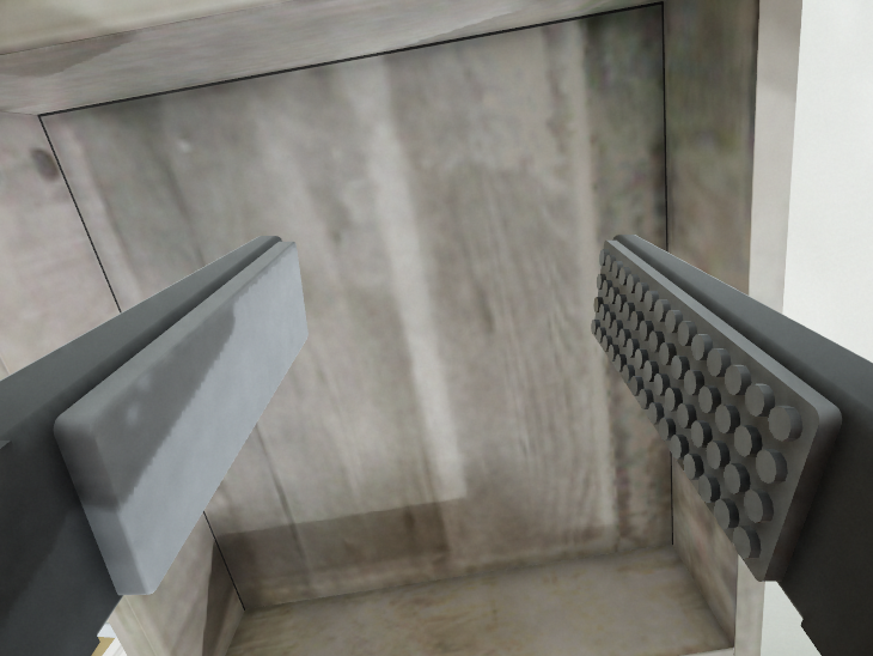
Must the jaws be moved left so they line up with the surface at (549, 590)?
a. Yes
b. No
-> b
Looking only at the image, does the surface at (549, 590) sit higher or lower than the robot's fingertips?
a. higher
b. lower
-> b
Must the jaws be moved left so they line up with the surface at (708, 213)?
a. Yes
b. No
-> b
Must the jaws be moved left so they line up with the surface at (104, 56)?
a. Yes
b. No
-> a
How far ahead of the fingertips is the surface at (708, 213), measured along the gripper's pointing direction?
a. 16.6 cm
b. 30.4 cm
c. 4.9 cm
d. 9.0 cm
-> d
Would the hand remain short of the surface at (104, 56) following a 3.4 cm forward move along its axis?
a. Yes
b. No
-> a
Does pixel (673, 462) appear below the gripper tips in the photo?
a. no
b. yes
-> b
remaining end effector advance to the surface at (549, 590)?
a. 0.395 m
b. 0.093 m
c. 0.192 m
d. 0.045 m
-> b
